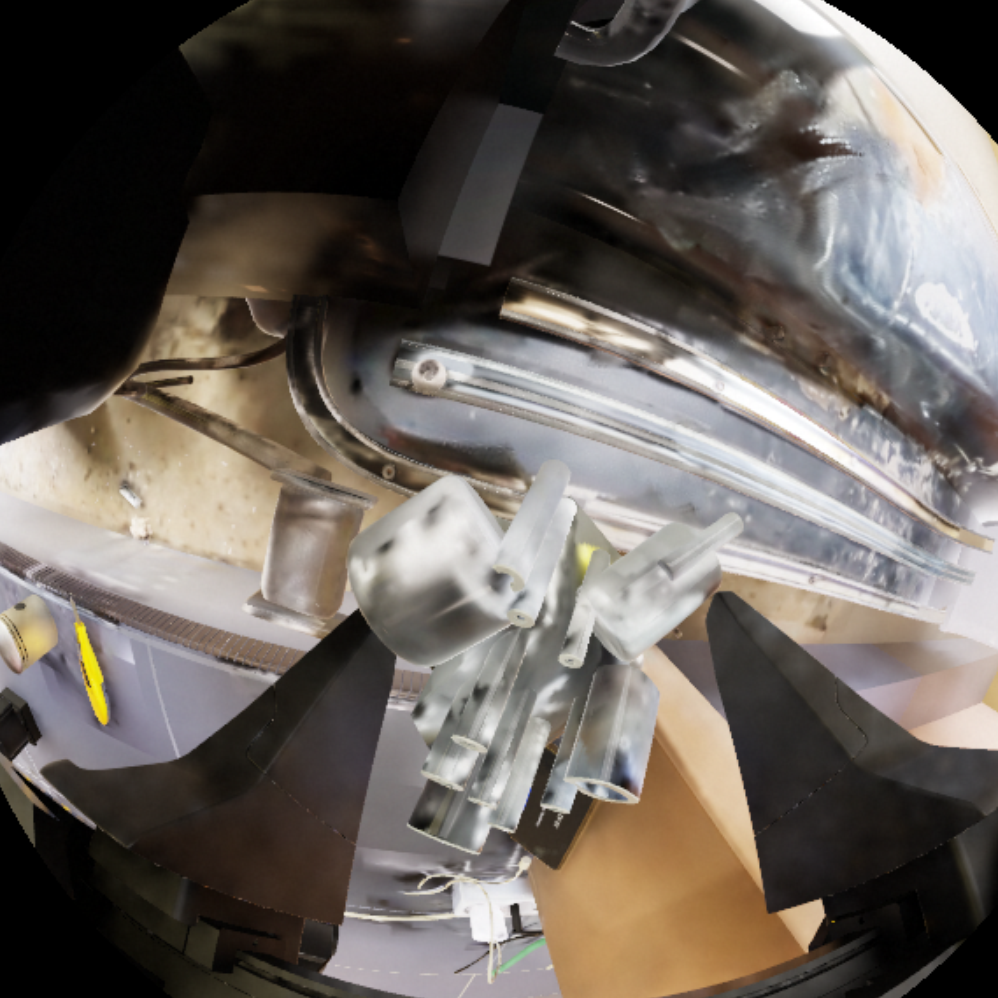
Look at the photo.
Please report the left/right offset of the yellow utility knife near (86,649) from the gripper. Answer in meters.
Left: 0.411 m

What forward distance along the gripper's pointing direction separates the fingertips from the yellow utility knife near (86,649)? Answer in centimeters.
3.9 cm

